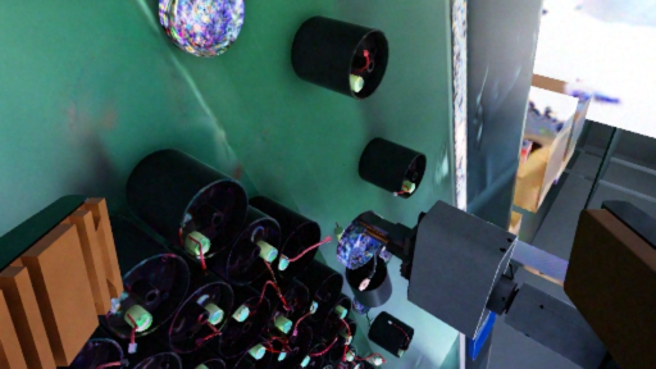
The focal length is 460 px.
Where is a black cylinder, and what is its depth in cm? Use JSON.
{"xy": [396, 340], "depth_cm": 102.6}
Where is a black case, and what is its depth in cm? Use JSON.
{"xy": [253, 255], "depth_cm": 45.7}
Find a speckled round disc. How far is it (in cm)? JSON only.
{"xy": [354, 237], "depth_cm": 53.2}
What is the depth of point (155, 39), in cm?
37.8
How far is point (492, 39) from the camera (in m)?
1.024
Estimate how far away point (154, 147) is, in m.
0.417
